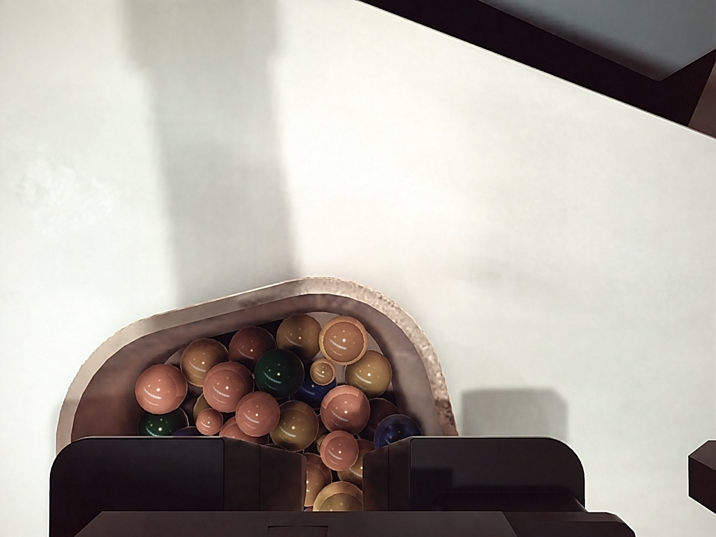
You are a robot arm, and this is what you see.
Prompt: quick check: point column 663, row 267 left or right of the tool tip
Response: Right.

Prompt: What three-part shift, in the hand's frame, reaches the red bead at column 344, row 446?
Response: 0 centimetres right, then 0 centimetres up, then 2 centimetres forward.

Prompt: lateral offset of the green bead at column 284, row 374 from the gripper fingers?
Response: 2 centimetres left.

